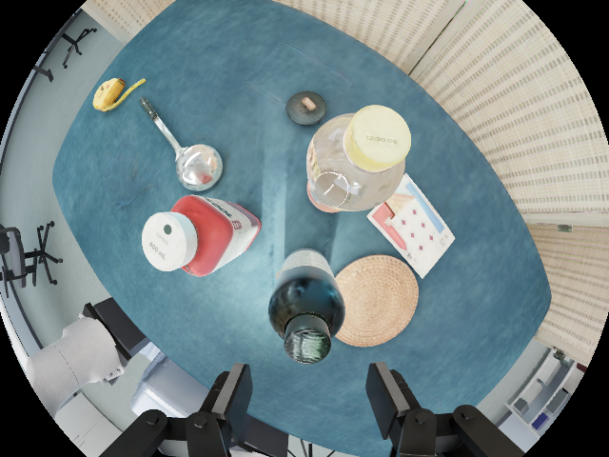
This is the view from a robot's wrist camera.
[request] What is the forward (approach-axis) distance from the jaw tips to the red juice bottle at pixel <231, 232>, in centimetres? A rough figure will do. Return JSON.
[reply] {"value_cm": 8}
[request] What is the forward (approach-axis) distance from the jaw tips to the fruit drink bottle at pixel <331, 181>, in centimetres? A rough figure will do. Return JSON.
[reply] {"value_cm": 4}
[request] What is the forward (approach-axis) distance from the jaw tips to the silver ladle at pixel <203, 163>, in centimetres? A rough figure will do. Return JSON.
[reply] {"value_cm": 18}
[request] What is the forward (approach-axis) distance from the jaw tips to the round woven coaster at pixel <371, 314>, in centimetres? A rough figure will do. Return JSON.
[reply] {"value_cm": 21}
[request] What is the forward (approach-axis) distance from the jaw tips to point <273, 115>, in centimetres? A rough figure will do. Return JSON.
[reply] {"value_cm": 22}
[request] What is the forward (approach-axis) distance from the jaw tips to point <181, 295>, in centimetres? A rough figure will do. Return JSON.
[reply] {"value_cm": 22}
